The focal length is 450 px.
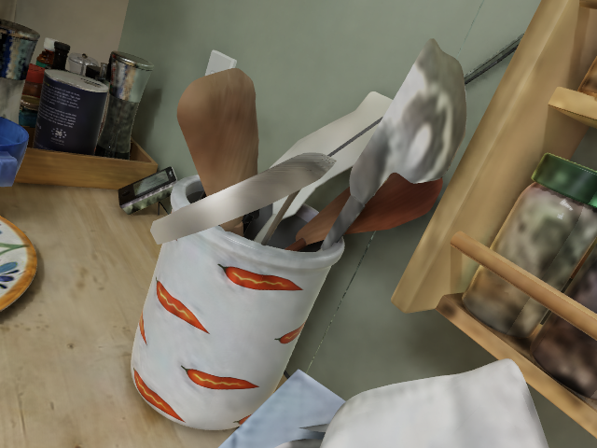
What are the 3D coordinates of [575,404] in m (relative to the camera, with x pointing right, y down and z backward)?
(0.133, 0.087, -0.217)

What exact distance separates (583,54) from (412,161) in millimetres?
99

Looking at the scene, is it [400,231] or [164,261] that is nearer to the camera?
[164,261]

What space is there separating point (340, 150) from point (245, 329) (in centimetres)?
16.4

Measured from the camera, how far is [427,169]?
0.824 ft

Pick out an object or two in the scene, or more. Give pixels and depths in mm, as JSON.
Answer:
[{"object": "large dark canister", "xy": [71, 123], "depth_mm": 646}, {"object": "serving utensil", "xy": [426, 140], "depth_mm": 257}, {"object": "silver metal utensil", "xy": [232, 206], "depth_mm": 145}, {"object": "brown wooden utensil", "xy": [225, 107], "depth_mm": 234}]

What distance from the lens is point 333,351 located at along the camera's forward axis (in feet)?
1.402

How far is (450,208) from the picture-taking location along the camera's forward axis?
0.784 feet

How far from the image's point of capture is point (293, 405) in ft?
0.772

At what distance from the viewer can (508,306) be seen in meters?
0.245

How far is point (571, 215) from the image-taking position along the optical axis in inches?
8.88

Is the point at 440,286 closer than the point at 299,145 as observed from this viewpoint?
Yes

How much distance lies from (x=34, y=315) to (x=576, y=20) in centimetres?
46.4

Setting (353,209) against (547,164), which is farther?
(353,209)

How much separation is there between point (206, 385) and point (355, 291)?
15.3 centimetres

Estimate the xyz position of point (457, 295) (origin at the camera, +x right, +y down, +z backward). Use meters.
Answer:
(0.099, 0.045, -0.281)

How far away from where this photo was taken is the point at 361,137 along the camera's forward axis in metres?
0.375

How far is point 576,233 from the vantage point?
0.227 metres
